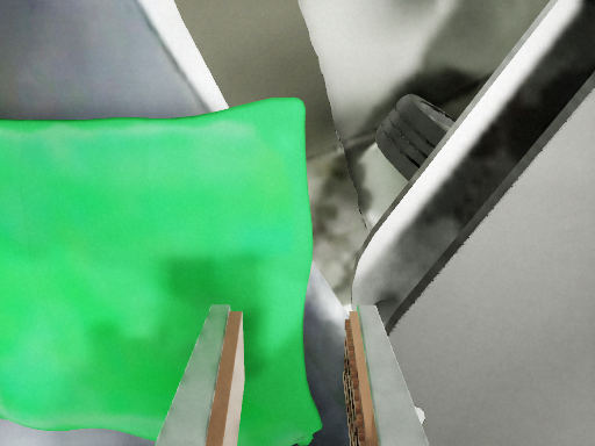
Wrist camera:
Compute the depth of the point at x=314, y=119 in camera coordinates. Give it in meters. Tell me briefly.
0.661 meters.
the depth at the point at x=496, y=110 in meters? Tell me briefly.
Looks like 0.375 meters.
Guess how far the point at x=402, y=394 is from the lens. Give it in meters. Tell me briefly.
0.138 meters from the camera.
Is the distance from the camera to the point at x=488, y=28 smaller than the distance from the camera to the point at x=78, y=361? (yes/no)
No
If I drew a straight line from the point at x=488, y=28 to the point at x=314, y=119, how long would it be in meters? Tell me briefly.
0.175 meters or so.
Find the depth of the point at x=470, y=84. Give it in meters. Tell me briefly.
Somewhere near 0.659 meters.
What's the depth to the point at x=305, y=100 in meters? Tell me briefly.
Its depth is about 0.654 meters.
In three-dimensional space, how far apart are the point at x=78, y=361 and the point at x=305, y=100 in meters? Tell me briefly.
Estimated: 0.472 meters.
